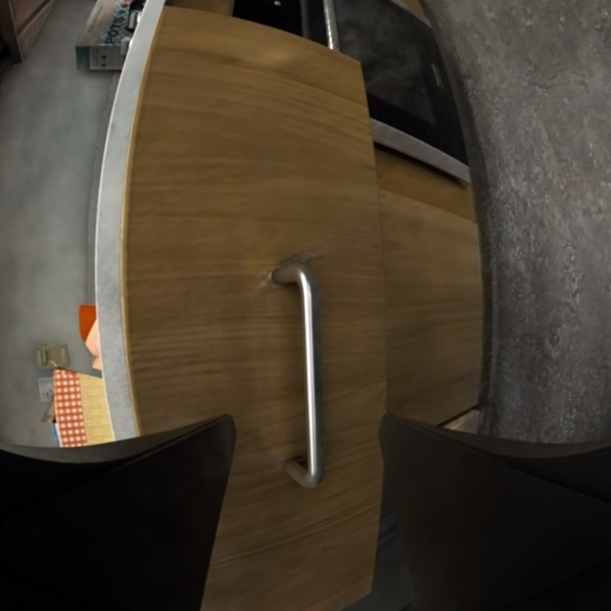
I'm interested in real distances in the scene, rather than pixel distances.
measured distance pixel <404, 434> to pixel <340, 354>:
98 mm
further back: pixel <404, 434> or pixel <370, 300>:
Pixel <370, 300>
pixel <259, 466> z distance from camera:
147 mm
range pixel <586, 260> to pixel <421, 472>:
789 mm
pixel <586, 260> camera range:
520 mm
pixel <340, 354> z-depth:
175 mm
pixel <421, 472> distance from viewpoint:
64 mm
